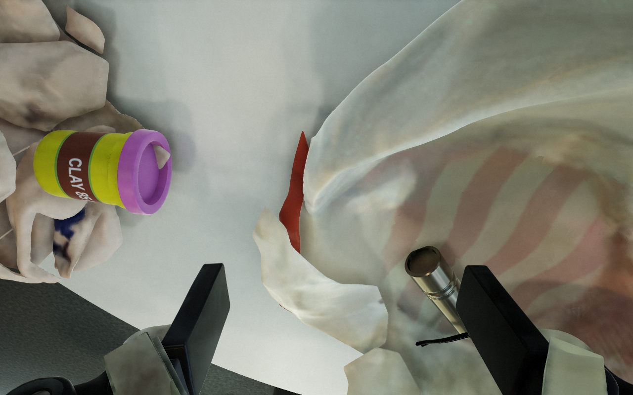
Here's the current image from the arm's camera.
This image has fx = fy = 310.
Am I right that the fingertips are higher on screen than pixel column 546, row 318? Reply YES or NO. YES
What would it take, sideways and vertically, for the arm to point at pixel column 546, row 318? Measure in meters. Right by 0.165 m; down by 0.107 m
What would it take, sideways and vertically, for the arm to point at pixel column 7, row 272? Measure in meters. Left by 0.202 m; down by 0.047 m
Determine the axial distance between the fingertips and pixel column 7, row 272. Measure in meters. Approx. 0.052 m
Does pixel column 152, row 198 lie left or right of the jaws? Left
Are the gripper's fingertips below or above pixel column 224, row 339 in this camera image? Above
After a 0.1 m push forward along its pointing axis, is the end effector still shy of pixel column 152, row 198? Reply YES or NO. NO
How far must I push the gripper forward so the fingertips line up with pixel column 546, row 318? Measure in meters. Approx. 0.072 m
